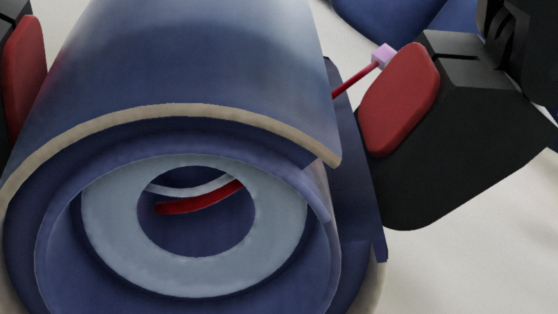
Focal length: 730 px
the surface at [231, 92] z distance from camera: 146 mm
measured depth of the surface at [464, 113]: 191 mm
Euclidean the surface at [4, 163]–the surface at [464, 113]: 119 mm
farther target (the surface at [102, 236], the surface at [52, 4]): the surface at [52, 4]
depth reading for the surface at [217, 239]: 198 mm
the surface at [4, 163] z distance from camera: 192 mm
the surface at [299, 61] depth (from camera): 173 mm
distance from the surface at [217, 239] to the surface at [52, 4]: 188 mm
